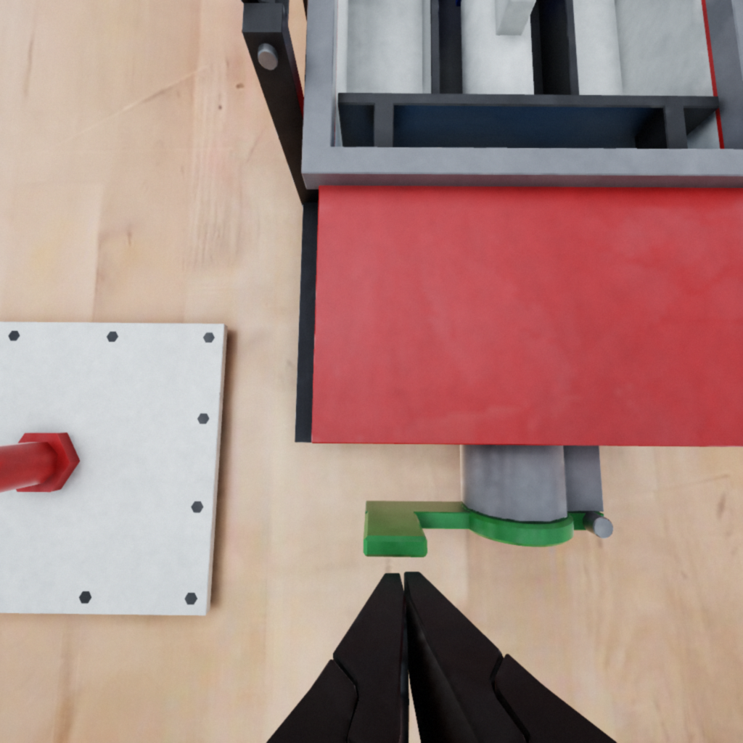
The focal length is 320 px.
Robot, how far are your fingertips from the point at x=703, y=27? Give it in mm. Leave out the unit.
193

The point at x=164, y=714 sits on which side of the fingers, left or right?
left

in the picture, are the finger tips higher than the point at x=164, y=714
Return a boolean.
True

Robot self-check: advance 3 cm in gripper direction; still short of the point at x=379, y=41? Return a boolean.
True

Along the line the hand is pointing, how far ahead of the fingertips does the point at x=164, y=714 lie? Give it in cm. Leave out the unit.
6.6

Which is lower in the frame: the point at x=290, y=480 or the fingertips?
The fingertips

